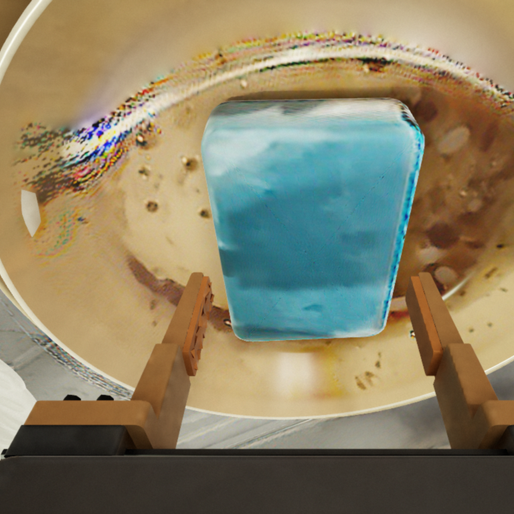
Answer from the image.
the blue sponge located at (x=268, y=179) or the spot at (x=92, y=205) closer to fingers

The blue sponge located at (x=268, y=179)

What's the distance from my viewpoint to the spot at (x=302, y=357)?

23.4cm

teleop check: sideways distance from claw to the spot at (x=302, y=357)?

0.3cm left

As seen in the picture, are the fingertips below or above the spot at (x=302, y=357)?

Above

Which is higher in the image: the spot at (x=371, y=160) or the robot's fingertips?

The spot at (x=371, y=160)

